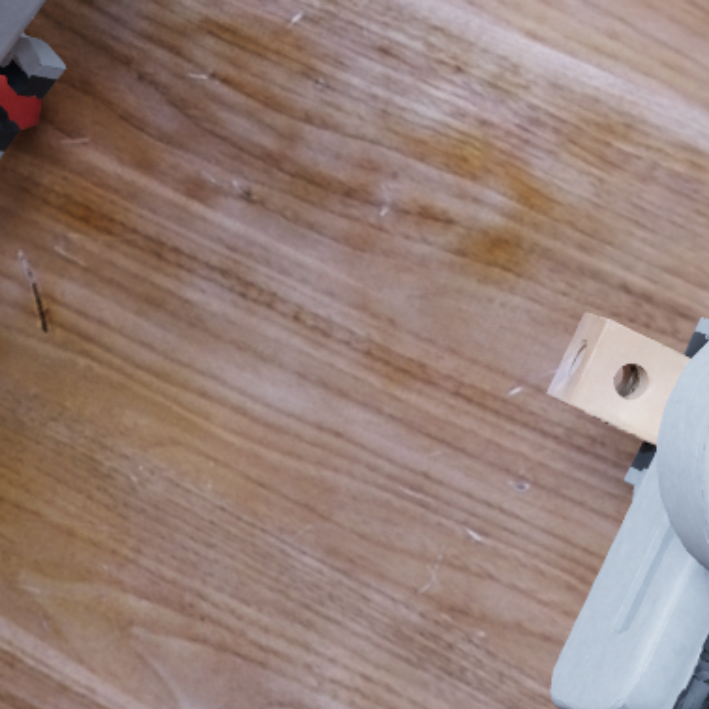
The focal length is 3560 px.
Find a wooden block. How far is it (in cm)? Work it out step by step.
Pixel: (601, 340)
Opposite edges: (600, 419), (641, 334)
Span in the image = sqrt((641 - 600)**2 + (419 - 334)**2) = 94 px
True span ~ 3.0 cm
Depth = focal length * true span / span in the image = 3560 * 3.0 / 94 = 113.6 cm
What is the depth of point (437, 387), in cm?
127.9
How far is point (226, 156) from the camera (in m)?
1.352
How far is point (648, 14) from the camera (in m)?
1.271
